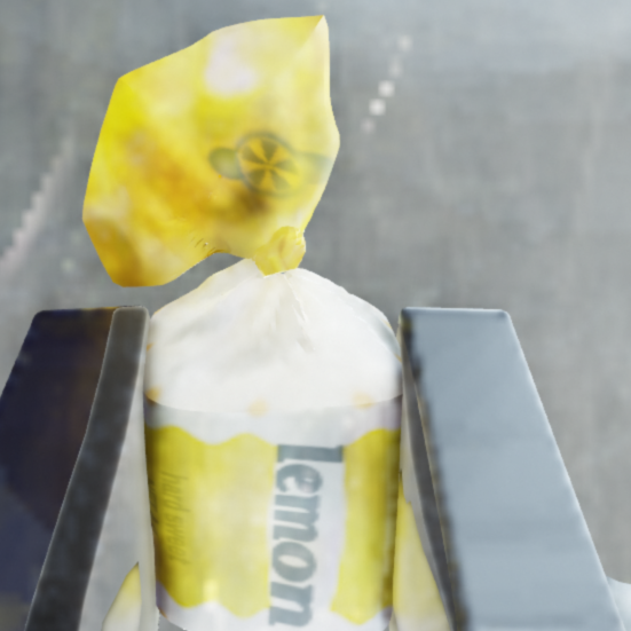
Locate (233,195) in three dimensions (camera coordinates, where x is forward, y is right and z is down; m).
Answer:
(0.075, -0.005, -0.007)

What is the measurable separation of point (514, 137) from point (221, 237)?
7.2 centimetres

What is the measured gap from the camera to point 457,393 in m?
0.072

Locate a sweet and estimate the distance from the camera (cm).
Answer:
(228,413), 7.4 cm

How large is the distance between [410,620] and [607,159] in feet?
0.287

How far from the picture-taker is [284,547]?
3.10 inches

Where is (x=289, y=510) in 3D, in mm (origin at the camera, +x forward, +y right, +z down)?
(77, -2, 11)

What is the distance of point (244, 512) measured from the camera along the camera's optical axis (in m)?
0.077

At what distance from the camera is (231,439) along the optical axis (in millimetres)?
75

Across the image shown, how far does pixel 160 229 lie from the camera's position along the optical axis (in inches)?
3.04

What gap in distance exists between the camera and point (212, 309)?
3.04 inches

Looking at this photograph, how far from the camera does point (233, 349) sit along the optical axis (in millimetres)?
75

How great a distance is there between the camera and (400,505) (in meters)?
0.076
